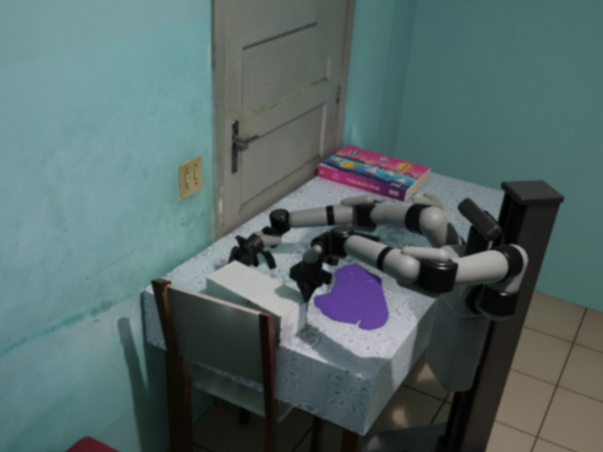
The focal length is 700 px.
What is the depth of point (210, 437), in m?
2.666
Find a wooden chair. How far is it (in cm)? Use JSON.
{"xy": [200, 330], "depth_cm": 198.6}
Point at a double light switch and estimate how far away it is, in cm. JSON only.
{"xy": [190, 176], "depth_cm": 214.3}
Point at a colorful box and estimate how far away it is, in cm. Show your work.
Position in the image: (360, 170)
Edge pixels: (326, 159), (421, 185)
Apparent size = sqrt((421 - 326)**2 + (185 - 159)**2) = 98 px
True size ~ 41.2 cm
Depth = focal length * true size / apparent size = 700 * 41.2 / 98 = 294.3 cm
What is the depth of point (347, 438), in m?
2.050
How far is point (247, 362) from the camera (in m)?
1.991
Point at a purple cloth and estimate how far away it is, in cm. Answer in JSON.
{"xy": [360, 300], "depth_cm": 213.4}
